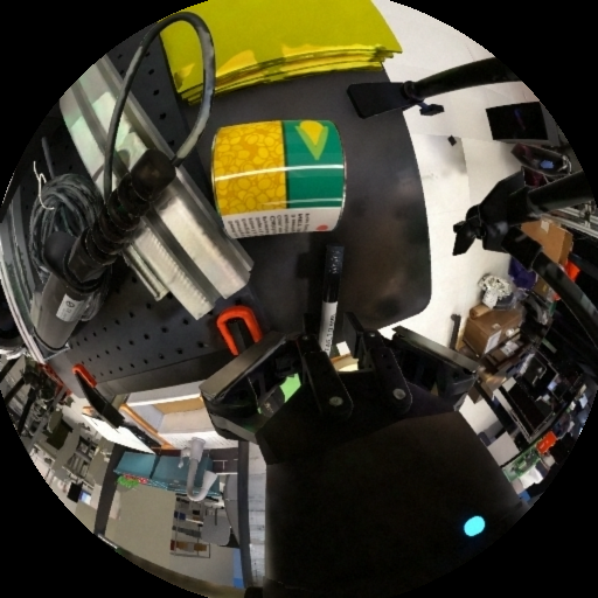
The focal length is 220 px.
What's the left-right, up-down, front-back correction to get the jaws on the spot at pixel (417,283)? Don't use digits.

Right nine centimetres, up three centimetres and forward one centimetre.

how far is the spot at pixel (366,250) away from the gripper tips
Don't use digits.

Six centimetres.

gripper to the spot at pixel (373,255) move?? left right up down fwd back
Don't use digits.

Right four centimetres, up five centimetres and forward one centimetre.

